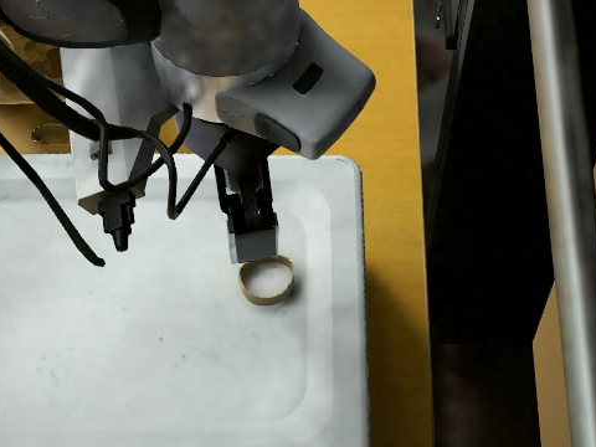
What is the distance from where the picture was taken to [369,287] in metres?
1.266

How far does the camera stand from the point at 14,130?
1.344 meters

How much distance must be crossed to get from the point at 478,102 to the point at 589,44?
0.461 ft

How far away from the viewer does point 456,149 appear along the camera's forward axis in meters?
1.591

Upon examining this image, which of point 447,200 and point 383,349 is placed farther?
point 447,200

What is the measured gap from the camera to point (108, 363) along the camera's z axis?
1059 millimetres

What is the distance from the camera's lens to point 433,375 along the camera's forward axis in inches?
78.83

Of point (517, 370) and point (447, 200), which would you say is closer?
point (447, 200)

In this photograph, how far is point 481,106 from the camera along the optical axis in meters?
1.518

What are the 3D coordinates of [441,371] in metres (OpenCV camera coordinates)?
(0.199, 0.206, 2.005)

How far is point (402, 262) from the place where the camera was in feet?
4.193

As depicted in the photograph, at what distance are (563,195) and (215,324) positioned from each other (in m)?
0.284

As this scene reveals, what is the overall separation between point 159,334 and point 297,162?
180 millimetres

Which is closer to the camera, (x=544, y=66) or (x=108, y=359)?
(x=108, y=359)

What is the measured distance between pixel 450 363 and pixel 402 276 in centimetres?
76.4

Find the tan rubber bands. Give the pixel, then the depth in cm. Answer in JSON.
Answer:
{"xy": [241, 270], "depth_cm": 109.0}

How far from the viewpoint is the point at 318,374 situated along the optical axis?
3.455 feet

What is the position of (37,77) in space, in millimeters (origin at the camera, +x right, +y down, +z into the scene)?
(-137, -77, 760)
